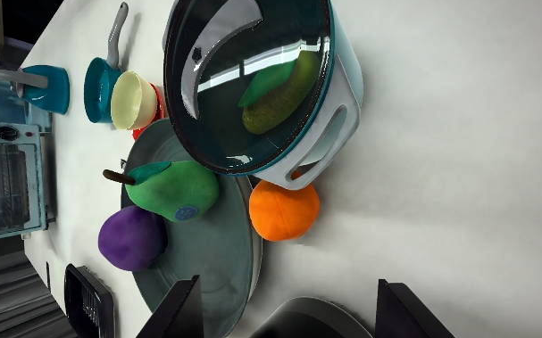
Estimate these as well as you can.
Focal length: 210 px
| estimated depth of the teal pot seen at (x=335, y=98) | 8.1 cm |
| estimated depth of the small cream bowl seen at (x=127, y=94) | 31.4 cm |
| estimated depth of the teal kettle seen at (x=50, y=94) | 52.6 cm |
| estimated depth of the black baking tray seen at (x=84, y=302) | 55.1 cm |
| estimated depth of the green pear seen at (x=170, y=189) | 18.3 cm |
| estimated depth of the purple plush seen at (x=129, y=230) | 26.1 cm |
